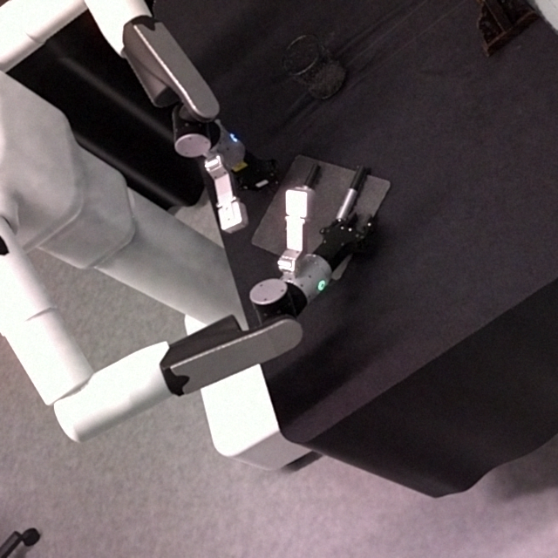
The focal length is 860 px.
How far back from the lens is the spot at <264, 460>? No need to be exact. 7 ft, roughly.
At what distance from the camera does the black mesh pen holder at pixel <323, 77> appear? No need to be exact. Approximately 5 ft.
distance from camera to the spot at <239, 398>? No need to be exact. Looks like 7 ft.
